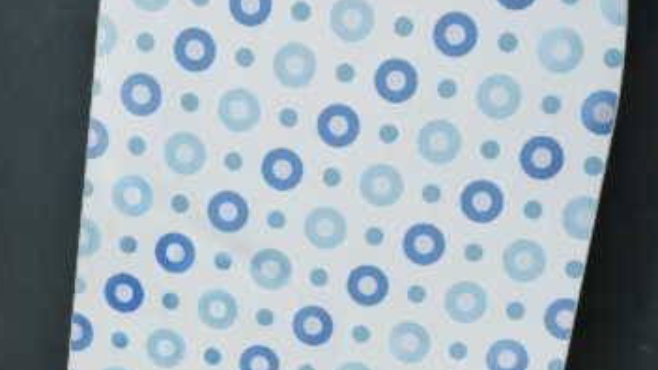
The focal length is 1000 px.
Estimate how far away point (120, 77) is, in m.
0.224
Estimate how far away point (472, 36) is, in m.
0.214
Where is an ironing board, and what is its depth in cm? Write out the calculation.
Pixel: (318, 210)
Opposite edges: (84, 192), (586, 255)
Size in pixels = √((586 − 84)² + (255 − 192)²) = 506 px
Actual size ≈ 11.5 cm
Distance from the camera = focal length × actual size / size in pixels = 1000 × 11.5 / 506 = 22.7 cm
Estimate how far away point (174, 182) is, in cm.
22.8
